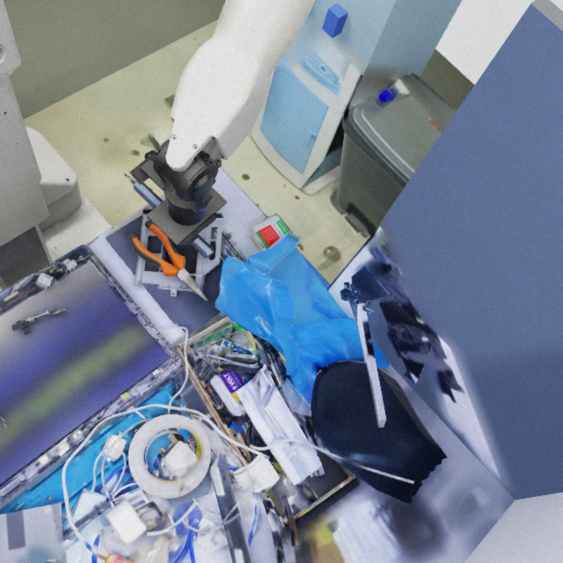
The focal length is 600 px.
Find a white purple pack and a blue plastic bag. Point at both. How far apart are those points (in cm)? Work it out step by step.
White purple pack: at (225, 392), depth ~ 92.3 cm
Blue plastic bag: at (246, 295), depth ~ 87.1 cm
Gap across the image ~ 15.5 cm
Depth gap = 92.3 - 87.1 = 5.2 cm
Total distance = sqrt(gap across the image**2 + depth gap**2) = sqrt(15.5**2 + 5.2**2) = 16.3 cm
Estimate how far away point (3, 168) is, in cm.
96.5
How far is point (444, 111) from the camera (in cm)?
162.5
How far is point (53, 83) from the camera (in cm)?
200.7
